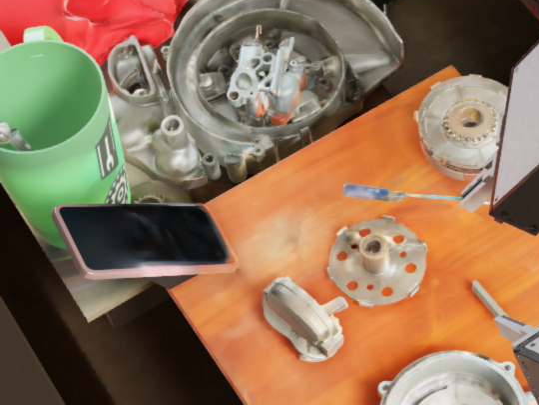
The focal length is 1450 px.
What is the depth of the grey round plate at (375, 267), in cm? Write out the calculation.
Actual size ≈ 9.1 cm
Opposite edges: (329, 276), (427, 247)
Apparent size = √((427 - 329)² + (276 - 247)²) = 102 px
Depth = focal length × actual size / apparent size = 1450 × 9.1 / 102 = 129.4 cm
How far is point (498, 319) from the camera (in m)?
0.960
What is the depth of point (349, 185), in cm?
123.5
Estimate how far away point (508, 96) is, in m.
1.178
